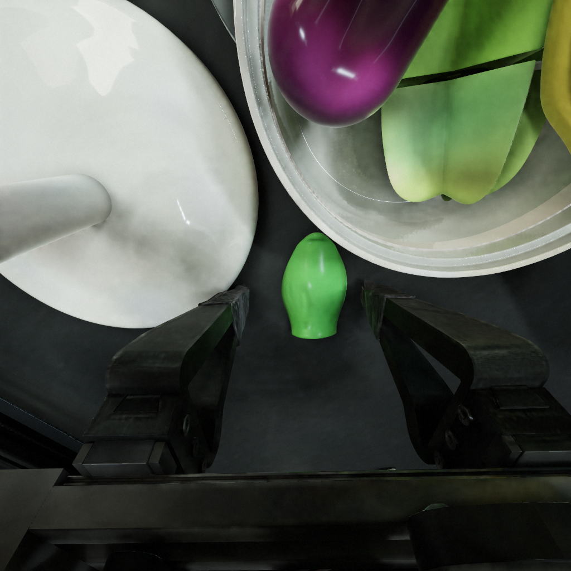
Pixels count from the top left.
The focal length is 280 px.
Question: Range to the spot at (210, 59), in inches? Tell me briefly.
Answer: It's about 4.2 in away.

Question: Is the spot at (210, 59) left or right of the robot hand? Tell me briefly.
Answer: For the spot at (210, 59), it's left.

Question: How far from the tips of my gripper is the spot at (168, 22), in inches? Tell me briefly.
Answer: I'd put it at 4.8 in.

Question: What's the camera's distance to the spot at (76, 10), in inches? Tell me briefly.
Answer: 3.6 in from the camera.

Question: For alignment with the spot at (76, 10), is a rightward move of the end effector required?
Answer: Nope

